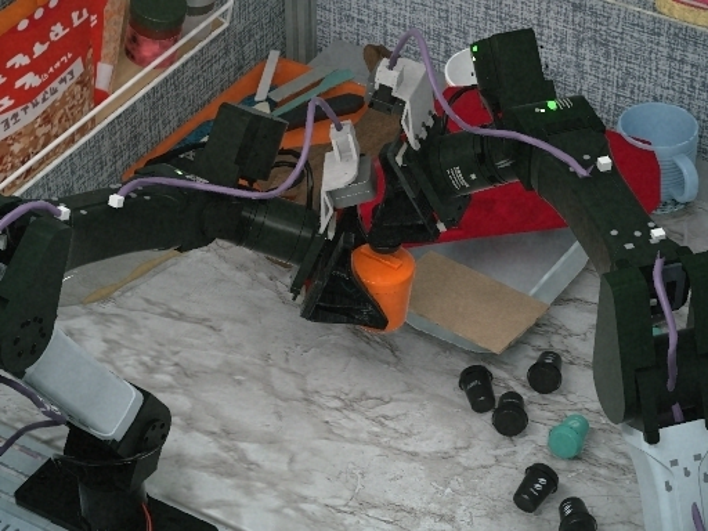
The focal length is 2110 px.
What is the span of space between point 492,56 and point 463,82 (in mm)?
679

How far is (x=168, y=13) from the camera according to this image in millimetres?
2209

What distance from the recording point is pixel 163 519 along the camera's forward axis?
2.01 m

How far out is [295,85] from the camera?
256.9 centimetres

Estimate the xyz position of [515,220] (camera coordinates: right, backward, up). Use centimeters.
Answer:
(17.2, -225.8, 4.8)

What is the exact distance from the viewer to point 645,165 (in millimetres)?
2338

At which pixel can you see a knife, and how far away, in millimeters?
(280, 94), 2553 millimeters

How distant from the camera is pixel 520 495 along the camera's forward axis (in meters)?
2.02

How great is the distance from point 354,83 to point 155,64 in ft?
1.40

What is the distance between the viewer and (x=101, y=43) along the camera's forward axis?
2.19m

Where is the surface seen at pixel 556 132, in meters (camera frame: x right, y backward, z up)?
(0.169, -1.761, 0.111)

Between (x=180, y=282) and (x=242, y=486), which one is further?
(x=180, y=282)

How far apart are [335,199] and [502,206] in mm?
389

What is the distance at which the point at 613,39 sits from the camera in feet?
8.06

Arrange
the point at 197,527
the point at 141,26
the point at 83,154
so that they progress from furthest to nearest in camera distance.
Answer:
the point at 83,154 > the point at 141,26 > the point at 197,527

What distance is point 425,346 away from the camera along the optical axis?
87.49 inches

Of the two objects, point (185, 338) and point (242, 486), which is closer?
point (242, 486)

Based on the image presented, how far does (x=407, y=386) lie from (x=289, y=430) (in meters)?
0.14
